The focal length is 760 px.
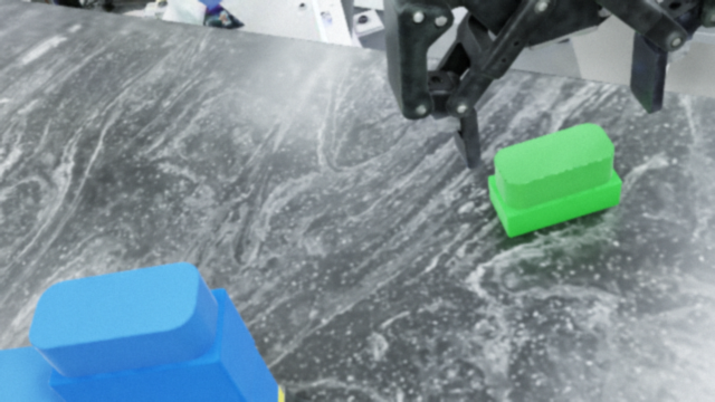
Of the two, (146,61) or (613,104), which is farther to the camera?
(146,61)

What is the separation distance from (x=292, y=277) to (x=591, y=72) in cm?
164.1

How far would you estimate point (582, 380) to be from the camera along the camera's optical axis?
1.148 feet

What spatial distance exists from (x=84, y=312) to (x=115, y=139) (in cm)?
29.2

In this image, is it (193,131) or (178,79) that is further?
(178,79)

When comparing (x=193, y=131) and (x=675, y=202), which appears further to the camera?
(x=193, y=131)

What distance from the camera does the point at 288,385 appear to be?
0.377 meters

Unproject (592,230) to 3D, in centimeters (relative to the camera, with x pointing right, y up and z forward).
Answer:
(12.5, -1.6, 40.3)

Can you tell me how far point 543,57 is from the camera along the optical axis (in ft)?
2.525

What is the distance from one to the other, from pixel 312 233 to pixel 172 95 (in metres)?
0.181

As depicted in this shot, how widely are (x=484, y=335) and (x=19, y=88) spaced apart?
0.421m

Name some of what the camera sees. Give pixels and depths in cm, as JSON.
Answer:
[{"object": "green block", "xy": [543, 197], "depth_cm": 39.4}]

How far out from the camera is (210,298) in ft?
0.876

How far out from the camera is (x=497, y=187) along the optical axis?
1.338 feet

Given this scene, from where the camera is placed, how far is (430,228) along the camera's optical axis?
16.71 inches

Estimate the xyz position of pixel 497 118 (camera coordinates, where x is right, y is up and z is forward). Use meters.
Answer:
(0.087, 0.051, 0.470)

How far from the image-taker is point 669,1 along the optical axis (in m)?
0.343

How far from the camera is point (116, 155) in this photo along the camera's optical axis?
0.516 metres
